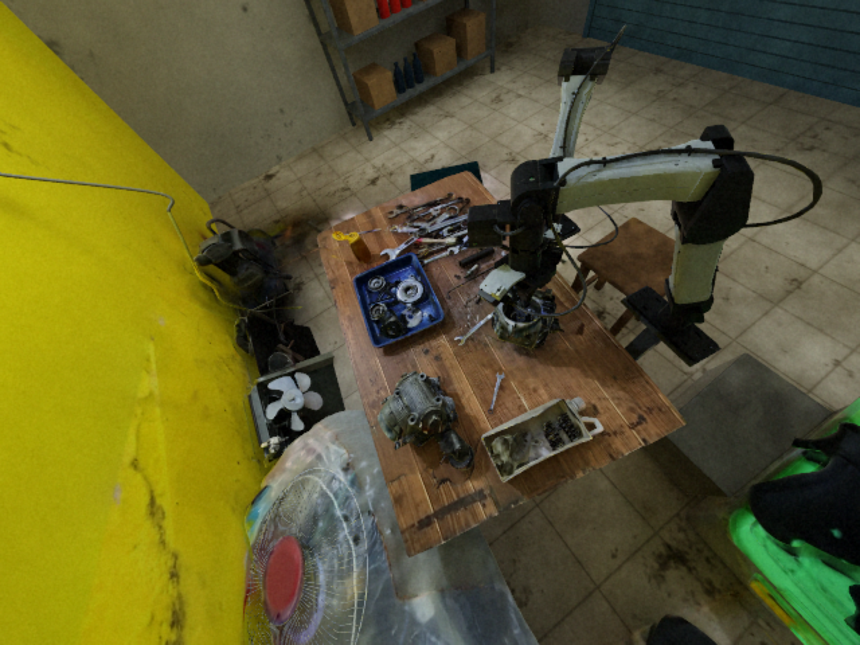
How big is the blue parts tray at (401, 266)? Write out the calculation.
True size ≈ 21.8 cm
Edge pixels: (361, 314), (430, 284)
Apparent size = √((430 − 361)² + (314 − 284)²) = 75 px
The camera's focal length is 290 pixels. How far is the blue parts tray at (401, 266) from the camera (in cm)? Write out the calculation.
Distance from the camera = focal length × true size / apparent size = 290 × 21.8 / 75 = 84.3 cm
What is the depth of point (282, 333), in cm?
155.4
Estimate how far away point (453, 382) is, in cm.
73.4
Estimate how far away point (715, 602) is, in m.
0.968
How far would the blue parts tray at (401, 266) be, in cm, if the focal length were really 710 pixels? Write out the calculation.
Distance from the camera = focal length × true size / apparent size = 710 × 21.8 / 75 = 206.4 cm
